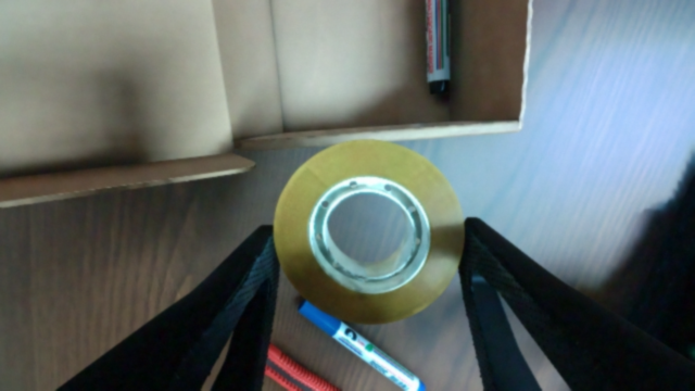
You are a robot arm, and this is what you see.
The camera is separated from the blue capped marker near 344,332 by 27.1 centimeters.
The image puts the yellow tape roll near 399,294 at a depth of 9.3 centimeters.
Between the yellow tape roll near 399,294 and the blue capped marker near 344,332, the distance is 20.0 centimeters.
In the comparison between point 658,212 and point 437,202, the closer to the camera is point 437,202.
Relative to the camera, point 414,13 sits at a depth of 22.3 centimeters.
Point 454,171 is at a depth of 25.0 centimeters.
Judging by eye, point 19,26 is 9.9 centimeters from the camera.
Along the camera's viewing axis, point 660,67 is 22.9 centimeters out.
